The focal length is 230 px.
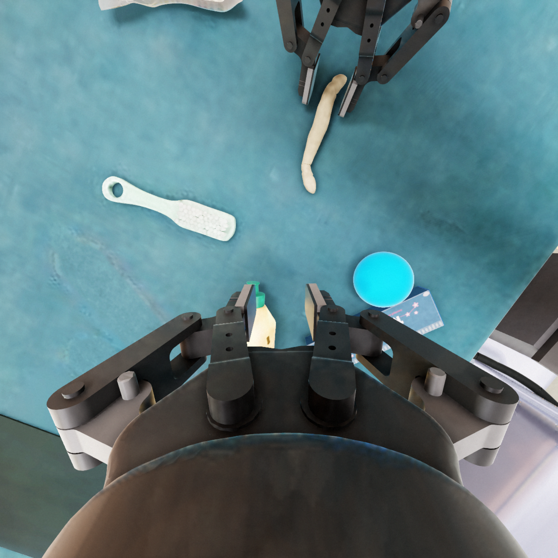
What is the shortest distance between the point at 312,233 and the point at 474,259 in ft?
0.671

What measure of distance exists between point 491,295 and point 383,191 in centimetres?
19.3

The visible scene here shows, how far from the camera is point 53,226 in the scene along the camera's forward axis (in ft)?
0.972

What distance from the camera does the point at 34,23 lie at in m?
0.259

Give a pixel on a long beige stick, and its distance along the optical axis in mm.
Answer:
(314,132), 257 mm

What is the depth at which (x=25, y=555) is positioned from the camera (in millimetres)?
386

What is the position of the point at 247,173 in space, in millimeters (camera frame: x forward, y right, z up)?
(280, -37, 126)

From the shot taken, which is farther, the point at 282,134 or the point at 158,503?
the point at 282,134

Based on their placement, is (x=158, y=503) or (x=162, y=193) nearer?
(x=158, y=503)

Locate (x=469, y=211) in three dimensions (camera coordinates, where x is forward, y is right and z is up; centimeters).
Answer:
(28.1, 23.0, 8.1)

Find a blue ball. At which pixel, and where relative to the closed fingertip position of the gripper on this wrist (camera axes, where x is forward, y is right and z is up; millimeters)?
(389, 289), offset (80, 110, 4)

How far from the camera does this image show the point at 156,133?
27.5cm

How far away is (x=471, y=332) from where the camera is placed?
307mm

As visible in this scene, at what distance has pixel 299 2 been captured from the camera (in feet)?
0.635

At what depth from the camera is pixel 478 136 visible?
0.267 meters

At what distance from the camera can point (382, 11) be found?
6.52 inches

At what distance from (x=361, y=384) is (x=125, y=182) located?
1.069ft

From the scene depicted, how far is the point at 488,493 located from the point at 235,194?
58.3cm

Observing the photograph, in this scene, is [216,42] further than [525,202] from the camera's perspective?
No
